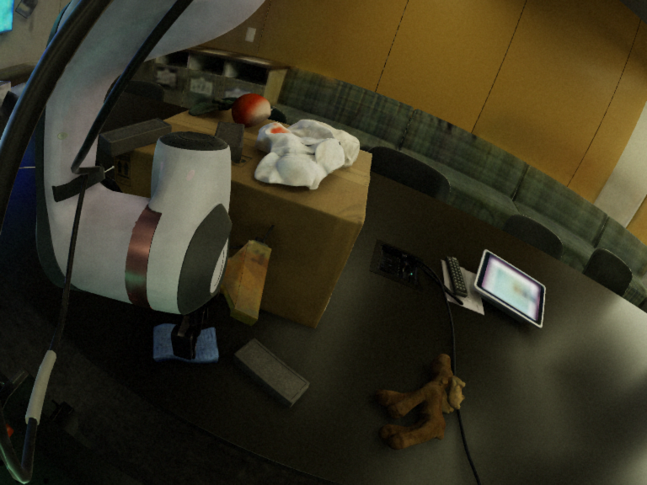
Work out how much farther the tablet at 504,285 lies from the camera than pixel 481,409 does.
[A] 295 mm
[B] 205 mm
-> A
Tell me if pixel 413,452 is nearer to the camera than 210 mm.
[A] Yes
[B] No
-> B
I'd like the distance from the camera to the remote at 457,281.
[A] 3849 mm
[B] 1815 mm
[C] 856 mm
[D] 8163 mm
-> C
Can you tell how far the brown plush toy at 396,436 is from the camera?
[A] 842 mm
[B] 427 mm
-> B
In three-dimensional space, how far apart are the brown plush toy at 396,436 and pixel 145,214?
[A] 275 mm
[B] 465 mm
-> B
How far away does pixel 145,214 sit from the point where this was shot?
[A] 113 mm
[B] 433 mm
[C] 221 mm
[D] 848 mm
-> C
